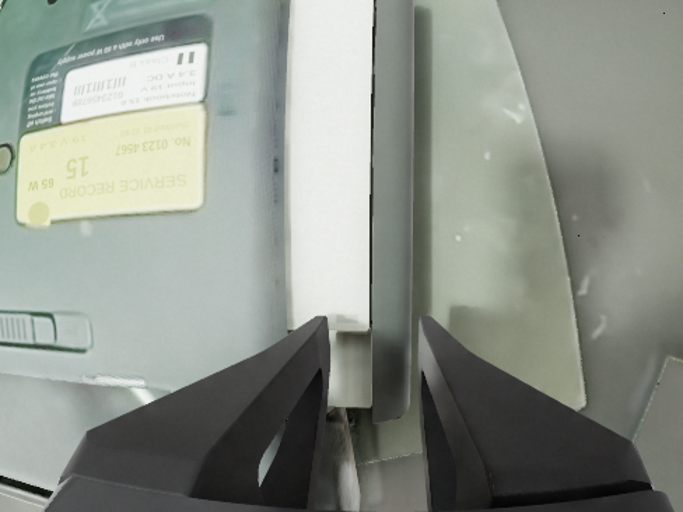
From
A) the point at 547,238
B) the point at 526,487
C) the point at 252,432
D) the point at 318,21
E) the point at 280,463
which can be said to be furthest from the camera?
the point at 547,238

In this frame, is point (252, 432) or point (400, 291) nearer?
point (252, 432)

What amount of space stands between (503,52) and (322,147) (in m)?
0.074

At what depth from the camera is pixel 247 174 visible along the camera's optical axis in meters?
0.119

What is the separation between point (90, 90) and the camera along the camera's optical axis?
0.124 metres

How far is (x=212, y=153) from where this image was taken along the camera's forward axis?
0.393 ft

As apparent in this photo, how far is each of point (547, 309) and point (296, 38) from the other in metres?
0.118

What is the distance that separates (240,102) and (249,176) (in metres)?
0.021

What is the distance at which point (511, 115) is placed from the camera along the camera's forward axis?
0.143 m

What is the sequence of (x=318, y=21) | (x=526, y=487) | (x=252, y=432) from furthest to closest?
(x=318, y=21) → (x=252, y=432) → (x=526, y=487)

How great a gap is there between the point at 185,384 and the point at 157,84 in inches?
3.34

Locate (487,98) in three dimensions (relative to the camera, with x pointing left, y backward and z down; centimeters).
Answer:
(-4.7, -14.4, -5.3)

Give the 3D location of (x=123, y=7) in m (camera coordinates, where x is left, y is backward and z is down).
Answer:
(0.070, -0.122, -0.078)

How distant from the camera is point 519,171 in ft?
0.474

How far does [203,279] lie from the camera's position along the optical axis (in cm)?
12.1

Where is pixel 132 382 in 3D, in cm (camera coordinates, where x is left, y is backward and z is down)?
(6.3, -12.5, 3.6)

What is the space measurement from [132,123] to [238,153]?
3.5 cm

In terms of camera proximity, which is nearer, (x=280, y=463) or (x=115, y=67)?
(x=280, y=463)

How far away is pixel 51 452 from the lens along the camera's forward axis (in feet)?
0.439

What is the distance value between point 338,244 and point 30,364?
11.1cm

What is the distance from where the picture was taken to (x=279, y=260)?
121 millimetres

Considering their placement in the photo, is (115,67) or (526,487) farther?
(115,67)

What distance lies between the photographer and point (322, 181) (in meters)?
0.122
